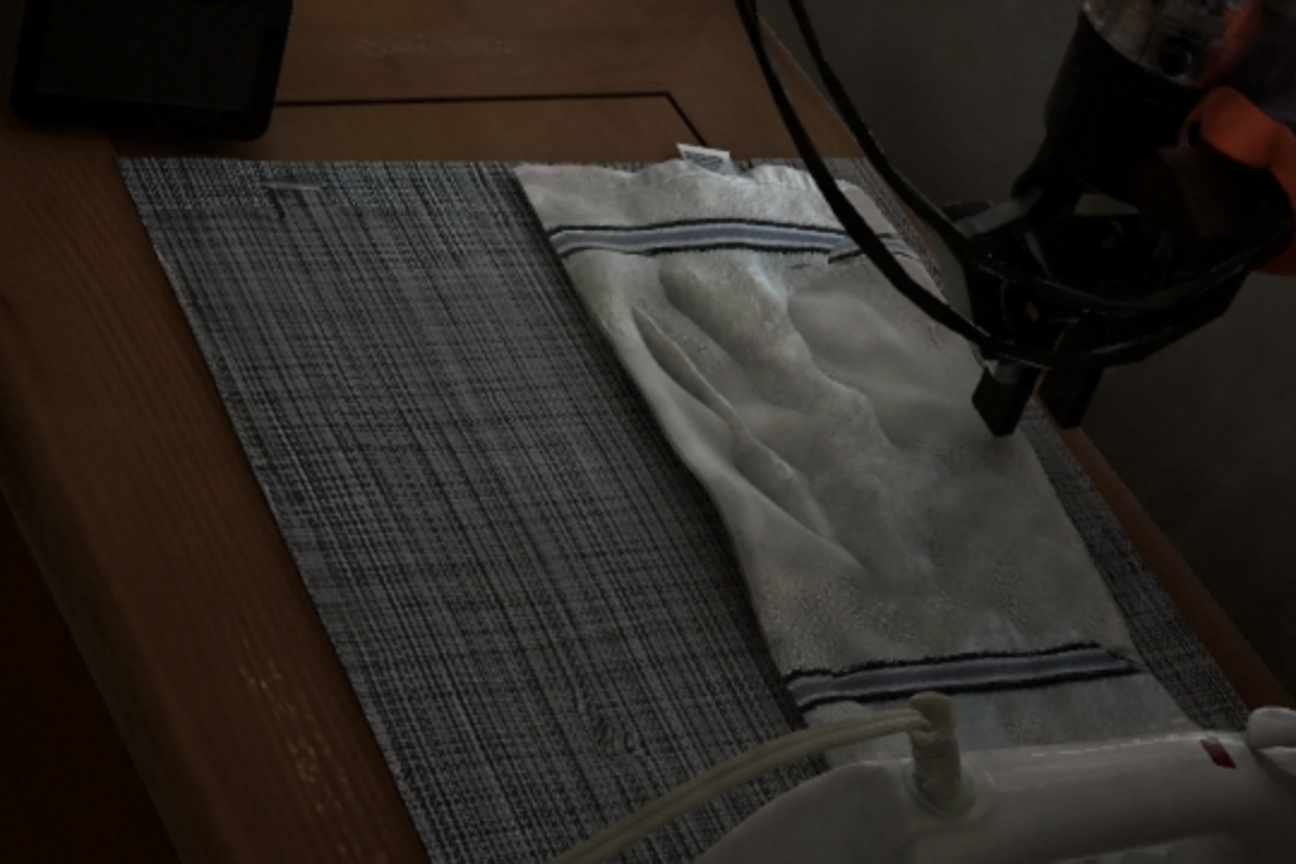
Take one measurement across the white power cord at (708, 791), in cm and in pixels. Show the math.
Actual span ≈ 9.2 cm
Edge pixels: (581, 842), (916, 710)
Span in the image = √((916 − 581)² + (842 − 710)²) = 360 px
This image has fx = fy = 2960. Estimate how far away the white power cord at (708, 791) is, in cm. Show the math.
Depth = focal length × actual span / span in the image = 2960 × 9.2 / 360 = 75.6 cm
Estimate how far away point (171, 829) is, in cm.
88.6
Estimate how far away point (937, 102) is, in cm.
135.1
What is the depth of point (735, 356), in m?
1.109
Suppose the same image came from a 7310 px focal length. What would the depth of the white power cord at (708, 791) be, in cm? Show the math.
Depth = focal length × actual span / span in the image = 7310 × 9.2 / 360 = 186.8 cm
